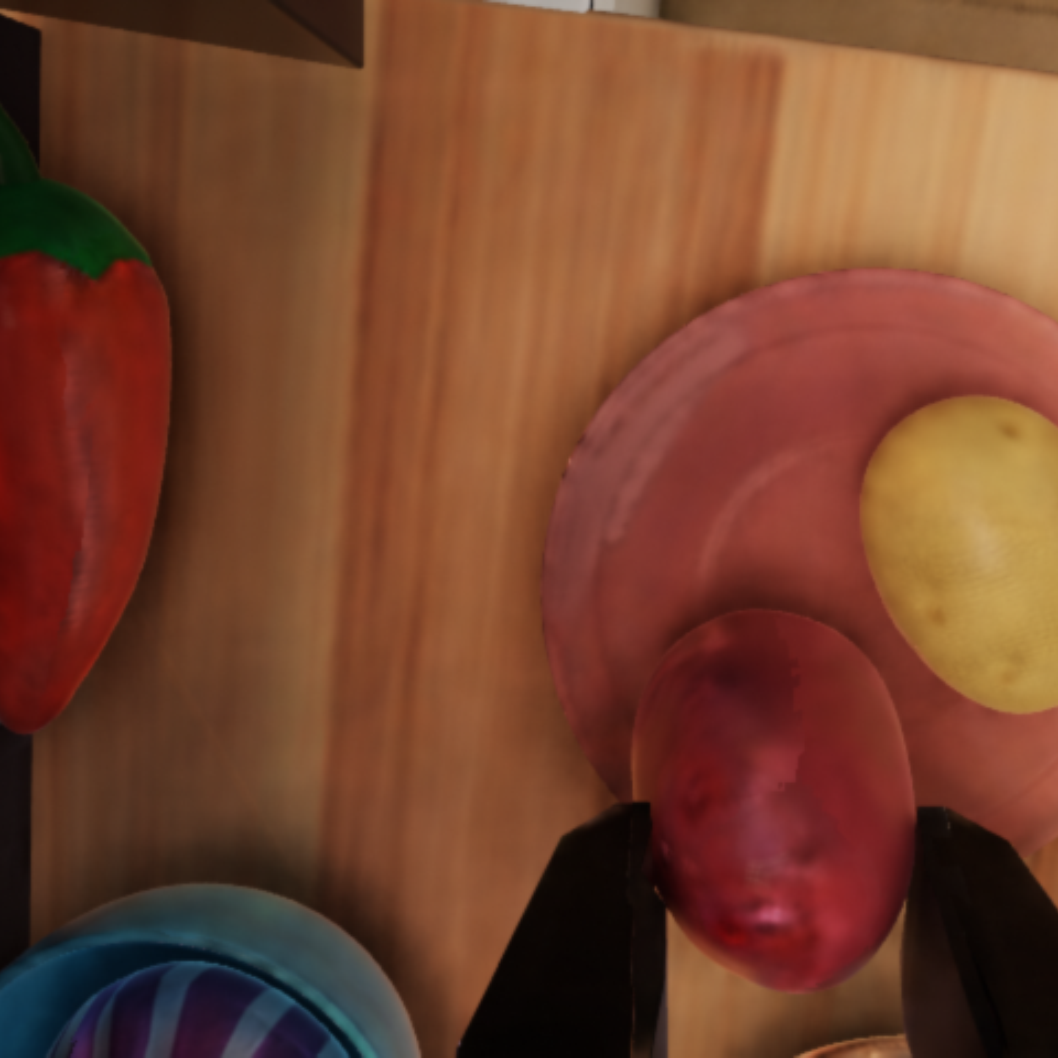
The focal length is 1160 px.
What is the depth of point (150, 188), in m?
0.17
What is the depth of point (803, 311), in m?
0.17
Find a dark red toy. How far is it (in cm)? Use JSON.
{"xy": [794, 867], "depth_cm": 11.9}
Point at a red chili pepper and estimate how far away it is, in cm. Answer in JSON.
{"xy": [89, 375], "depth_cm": 15.1}
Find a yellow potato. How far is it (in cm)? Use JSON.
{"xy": [953, 536], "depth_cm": 14.9}
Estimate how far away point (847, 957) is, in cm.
12.2
